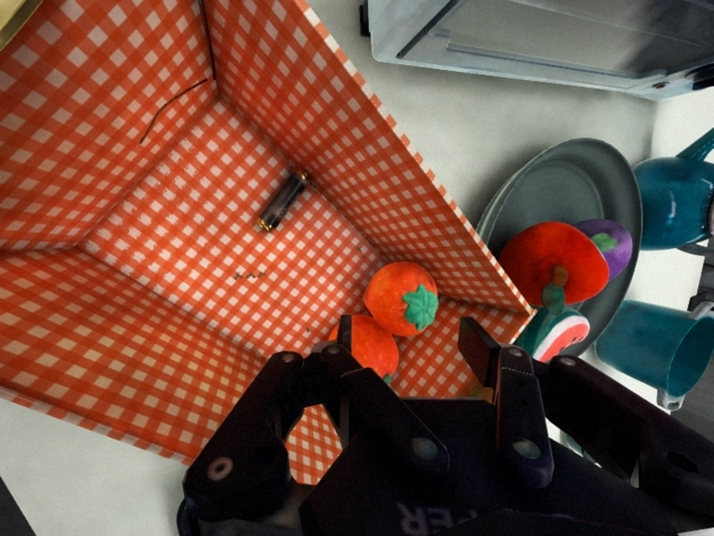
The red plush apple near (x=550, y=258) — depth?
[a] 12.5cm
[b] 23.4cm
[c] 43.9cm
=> [b]
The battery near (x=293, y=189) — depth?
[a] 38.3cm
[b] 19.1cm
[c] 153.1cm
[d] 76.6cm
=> [b]
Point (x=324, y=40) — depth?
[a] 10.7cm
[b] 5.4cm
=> [a]
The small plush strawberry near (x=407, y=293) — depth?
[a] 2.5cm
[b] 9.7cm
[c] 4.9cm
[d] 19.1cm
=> [d]
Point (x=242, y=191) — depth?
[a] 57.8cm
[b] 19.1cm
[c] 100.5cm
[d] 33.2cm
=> [b]
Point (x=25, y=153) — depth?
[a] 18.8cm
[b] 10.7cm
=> [b]
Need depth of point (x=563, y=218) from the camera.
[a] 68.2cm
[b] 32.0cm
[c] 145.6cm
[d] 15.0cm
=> [b]
